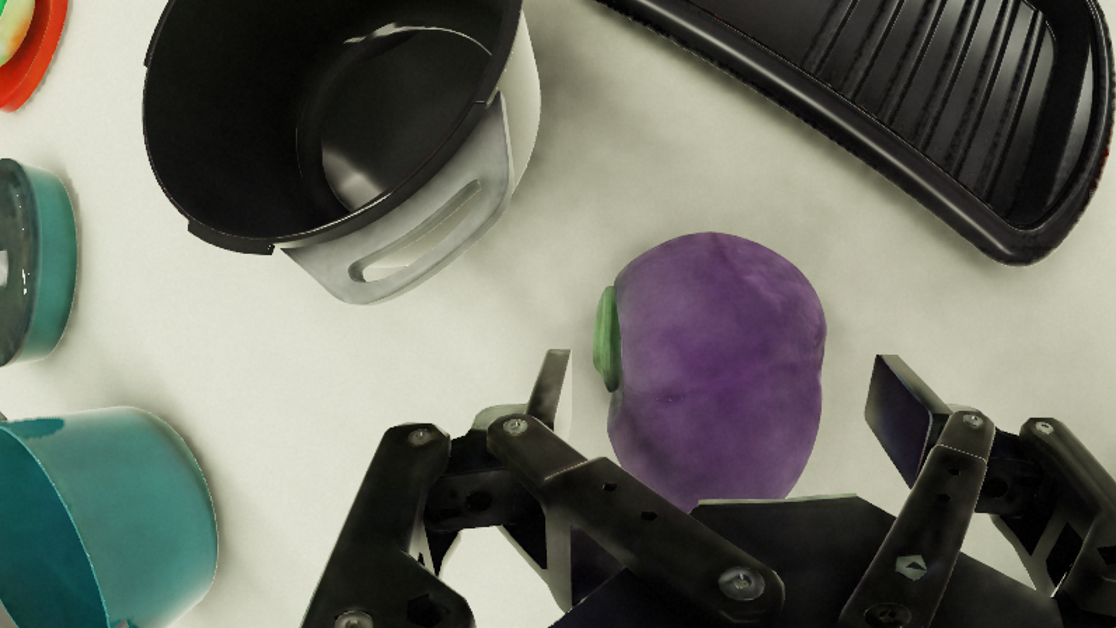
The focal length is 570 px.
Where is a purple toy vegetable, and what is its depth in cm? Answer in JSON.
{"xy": [698, 339], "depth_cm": 14.1}
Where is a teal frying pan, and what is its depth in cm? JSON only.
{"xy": [39, 342], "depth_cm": 19.3}
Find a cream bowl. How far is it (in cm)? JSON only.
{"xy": [3, 39], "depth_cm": 19.2}
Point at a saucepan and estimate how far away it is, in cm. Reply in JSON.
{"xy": [401, 65], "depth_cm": 20.7}
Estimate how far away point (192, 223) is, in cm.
11.7
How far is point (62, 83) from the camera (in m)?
0.221
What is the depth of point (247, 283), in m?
0.207
